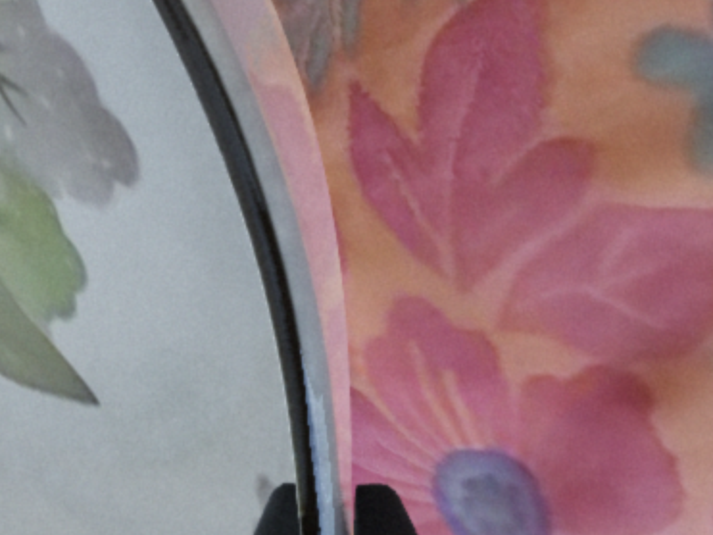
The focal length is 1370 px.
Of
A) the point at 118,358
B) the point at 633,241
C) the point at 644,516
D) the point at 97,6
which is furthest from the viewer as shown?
the point at 644,516

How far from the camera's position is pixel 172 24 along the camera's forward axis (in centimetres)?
8.0

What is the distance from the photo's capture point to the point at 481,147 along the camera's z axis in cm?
25.4

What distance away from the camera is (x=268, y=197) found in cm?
8.3

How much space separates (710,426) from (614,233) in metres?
0.04

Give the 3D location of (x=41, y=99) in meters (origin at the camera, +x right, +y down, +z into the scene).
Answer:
(-0.037, -0.020, 0.159)

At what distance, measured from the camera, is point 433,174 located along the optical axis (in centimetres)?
26.5

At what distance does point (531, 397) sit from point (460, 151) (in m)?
0.06

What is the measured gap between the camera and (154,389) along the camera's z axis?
0.17 meters

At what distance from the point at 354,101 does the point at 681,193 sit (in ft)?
0.24

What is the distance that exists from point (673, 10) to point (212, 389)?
9.8cm

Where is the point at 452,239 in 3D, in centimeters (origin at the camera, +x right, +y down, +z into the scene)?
(1.9, -0.5, 27.0)

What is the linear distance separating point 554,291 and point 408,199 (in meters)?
0.04

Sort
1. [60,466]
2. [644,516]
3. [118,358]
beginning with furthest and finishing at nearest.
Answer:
[644,516], [60,466], [118,358]

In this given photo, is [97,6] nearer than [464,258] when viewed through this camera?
Yes

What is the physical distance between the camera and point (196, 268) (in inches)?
6.03

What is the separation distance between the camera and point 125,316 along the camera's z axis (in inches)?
6.72

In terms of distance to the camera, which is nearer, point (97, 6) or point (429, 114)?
point (97, 6)

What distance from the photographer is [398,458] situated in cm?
32.2

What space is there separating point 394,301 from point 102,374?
116 mm

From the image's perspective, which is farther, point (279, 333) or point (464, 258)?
point (464, 258)

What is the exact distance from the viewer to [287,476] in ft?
0.51

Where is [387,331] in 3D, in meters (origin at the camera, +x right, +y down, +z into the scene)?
(0.007, 0.014, 0.300)
